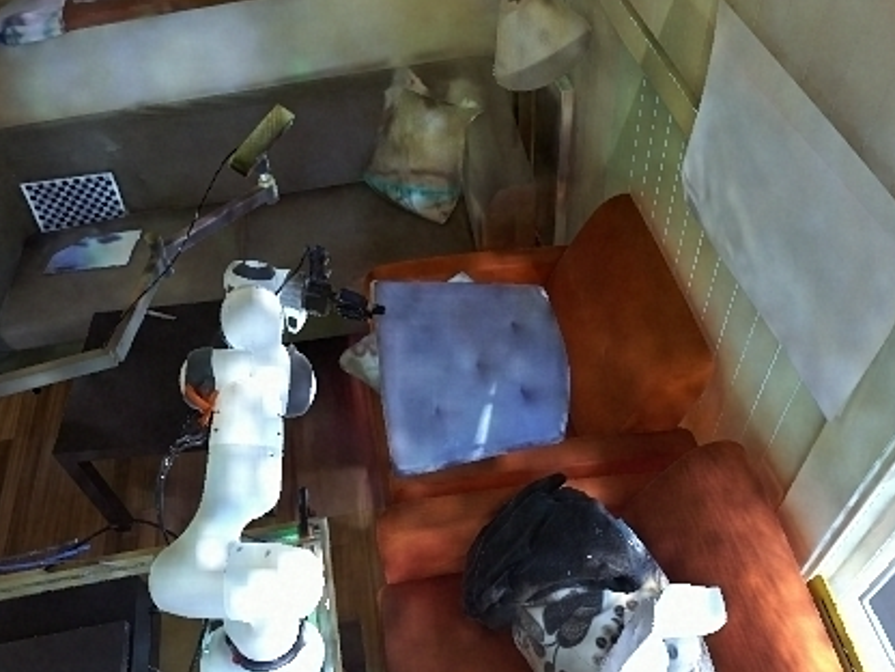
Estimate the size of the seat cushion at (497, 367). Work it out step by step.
True size ≈ 40.8 cm
Edges: (379, 380), (567, 361)
Apparent size = √((567 − 379)² + (380 − 361)²) = 189 px
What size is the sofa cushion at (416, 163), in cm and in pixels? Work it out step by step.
True size ≈ 36.8 cm
Edges: (403, 208), (435, 99)
Apparent size = √((435 − 403)² + (208 − 99)²) = 114 px
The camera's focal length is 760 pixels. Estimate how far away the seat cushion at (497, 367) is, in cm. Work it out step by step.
Depth = focal length × true size ÷ apparent size = 760 × 40.8 ÷ 189 = 164.1 cm
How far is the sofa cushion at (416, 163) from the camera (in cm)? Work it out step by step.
Depth = focal length × true size ÷ apparent size = 760 × 36.8 ÷ 114 = 245.3 cm
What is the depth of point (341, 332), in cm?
268.2
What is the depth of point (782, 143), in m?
1.184
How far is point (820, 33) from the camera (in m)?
1.066
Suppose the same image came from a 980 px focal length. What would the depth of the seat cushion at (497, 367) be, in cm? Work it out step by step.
Depth = focal length × true size ÷ apparent size = 980 × 40.8 ÷ 189 = 211.6 cm
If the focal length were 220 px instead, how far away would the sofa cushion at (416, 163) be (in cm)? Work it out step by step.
Depth = focal length × true size ÷ apparent size = 220 × 36.8 ÷ 114 = 71.0 cm
